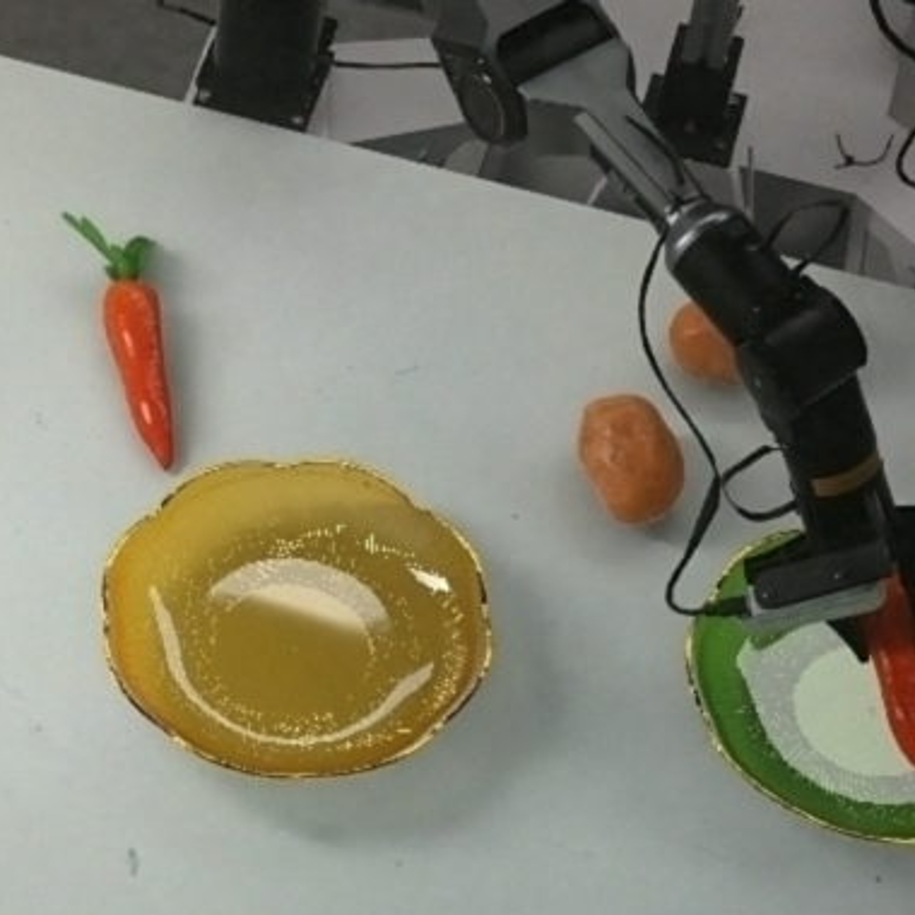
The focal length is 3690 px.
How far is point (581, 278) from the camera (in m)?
2.525
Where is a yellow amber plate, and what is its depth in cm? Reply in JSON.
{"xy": [285, 571], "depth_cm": 237.2}
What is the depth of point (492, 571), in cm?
238.6
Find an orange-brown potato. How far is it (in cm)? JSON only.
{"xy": [617, 449], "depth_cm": 237.6}
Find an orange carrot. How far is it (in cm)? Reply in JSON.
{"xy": [140, 311], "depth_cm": 244.2}
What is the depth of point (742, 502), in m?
2.427
